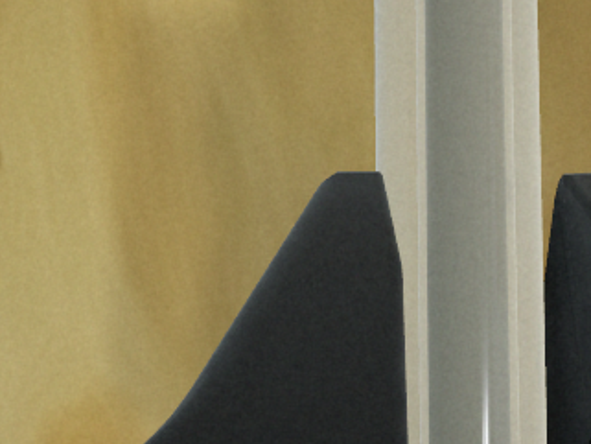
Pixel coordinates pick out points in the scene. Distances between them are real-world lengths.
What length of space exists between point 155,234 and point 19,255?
34 mm

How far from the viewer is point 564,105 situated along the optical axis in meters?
0.194

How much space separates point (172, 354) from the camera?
231 mm

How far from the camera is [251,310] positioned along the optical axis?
54 millimetres

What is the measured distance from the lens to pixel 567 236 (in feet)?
0.240

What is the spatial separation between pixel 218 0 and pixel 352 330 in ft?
0.623

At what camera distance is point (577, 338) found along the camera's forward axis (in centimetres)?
7.1

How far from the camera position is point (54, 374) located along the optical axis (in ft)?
0.811

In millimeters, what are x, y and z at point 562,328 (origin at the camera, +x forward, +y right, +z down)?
(75, 15, 6)

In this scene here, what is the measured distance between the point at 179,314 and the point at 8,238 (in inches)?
1.80

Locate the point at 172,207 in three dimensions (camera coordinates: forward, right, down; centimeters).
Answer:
(23.6, -2.1, -0.3)

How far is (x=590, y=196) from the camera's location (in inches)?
2.75

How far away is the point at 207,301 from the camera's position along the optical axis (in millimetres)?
228

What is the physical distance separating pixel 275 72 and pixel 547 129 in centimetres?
5.1

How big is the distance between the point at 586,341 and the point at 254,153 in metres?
0.160

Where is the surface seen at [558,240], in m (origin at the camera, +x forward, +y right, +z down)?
(0.076, 0.015, 0.001)

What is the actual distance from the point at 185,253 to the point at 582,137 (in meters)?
0.074

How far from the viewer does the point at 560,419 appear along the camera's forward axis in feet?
0.249
